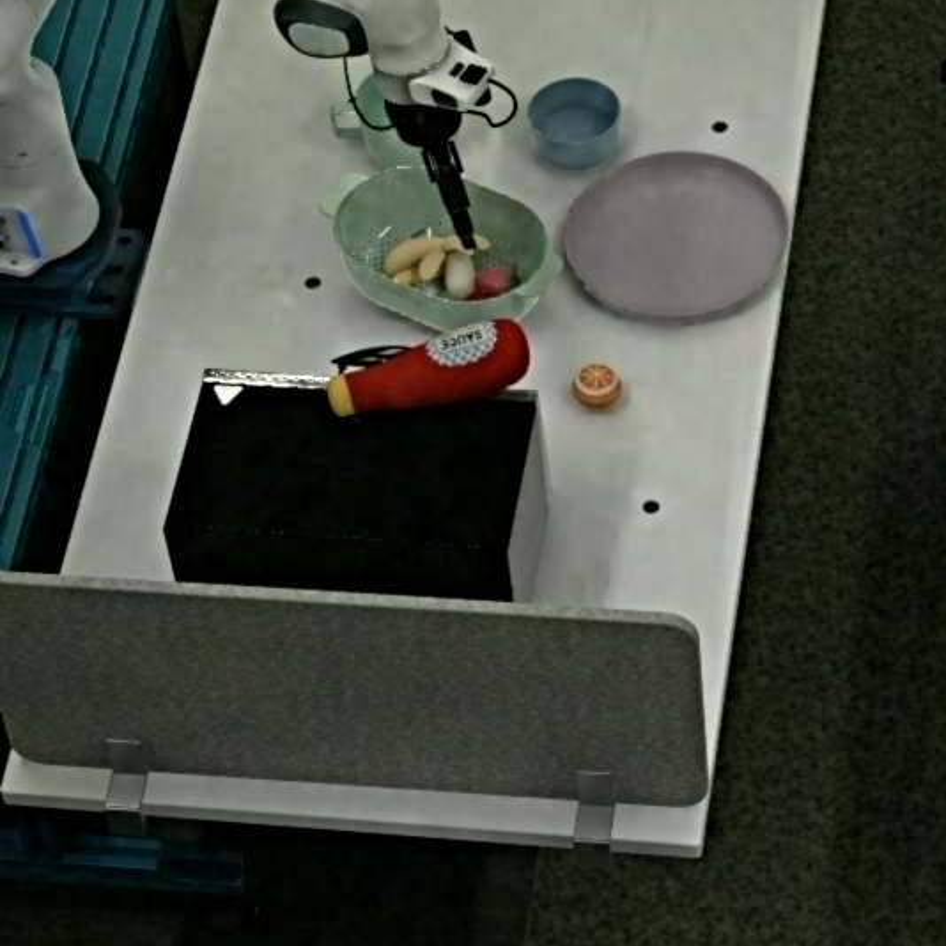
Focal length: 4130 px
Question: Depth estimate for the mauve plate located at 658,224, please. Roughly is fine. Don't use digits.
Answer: four hundred ninety-four centimetres

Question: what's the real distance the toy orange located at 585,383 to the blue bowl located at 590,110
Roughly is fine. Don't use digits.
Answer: forty-seven centimetres

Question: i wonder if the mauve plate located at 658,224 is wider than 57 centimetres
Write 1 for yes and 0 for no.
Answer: 0

